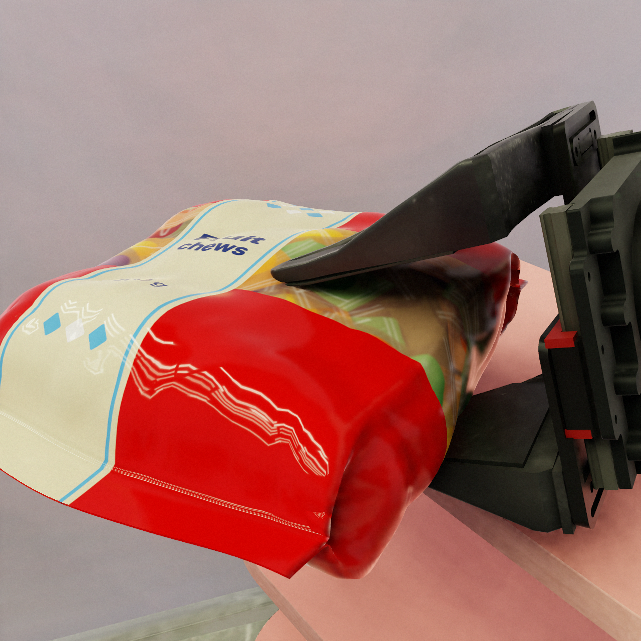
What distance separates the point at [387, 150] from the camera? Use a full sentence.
The point at [387, 150] appears at a camera distance of 555 millimeters.
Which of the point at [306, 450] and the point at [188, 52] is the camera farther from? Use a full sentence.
Checking the point at [306, 450] against the point at [188, 52], the farther from the camera turns out to be the point at [188, 52].
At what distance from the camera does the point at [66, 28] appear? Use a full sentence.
From the viewpoint of this photo, the point at [66, 28] is 462 millimeters away.
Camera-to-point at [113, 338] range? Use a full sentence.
The camera is separated from the point at [113, 338] by 200 millimeters.
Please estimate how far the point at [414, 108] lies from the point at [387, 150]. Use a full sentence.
The distance from the point at [414, 108] to the point at [387, 150] is 35 millimeters.
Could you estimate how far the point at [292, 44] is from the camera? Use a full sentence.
Along the camera's viewing axis, the point at [292, 44] is 503 millimeters out.
